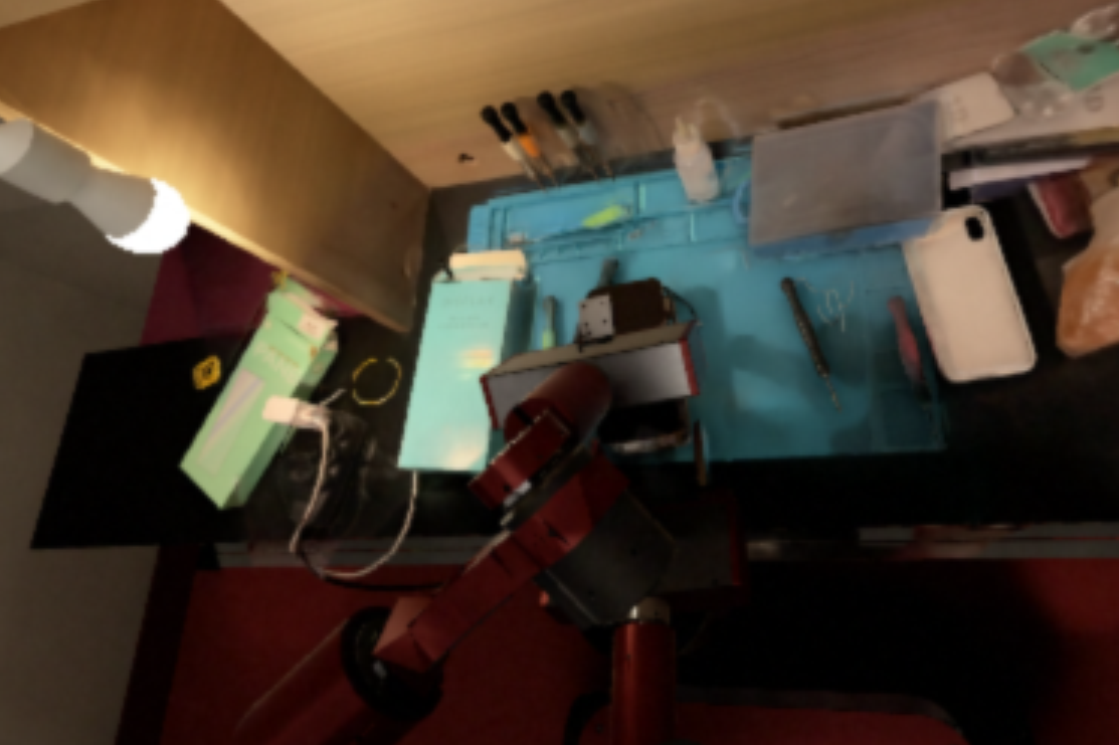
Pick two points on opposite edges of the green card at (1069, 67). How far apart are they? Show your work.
True size ≈ 5.7 cm
Opposite edges: (1053, 33), (1081, 90)
Size in the image = sqrt((1081 - 1053)^2 + (90 - 33)^2) = 64 px
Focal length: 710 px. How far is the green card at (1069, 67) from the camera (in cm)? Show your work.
Depth = focal length * true size / size in the image = 710 * 5.7 / 64 = 63.2 cm
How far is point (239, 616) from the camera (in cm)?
161.8
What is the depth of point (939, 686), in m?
1.187
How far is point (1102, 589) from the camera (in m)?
1.164
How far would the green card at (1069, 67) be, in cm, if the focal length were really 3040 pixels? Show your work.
Depth = focal length * true size / size in the image = 3040 * 5.7 / 64 = 270.8 cm
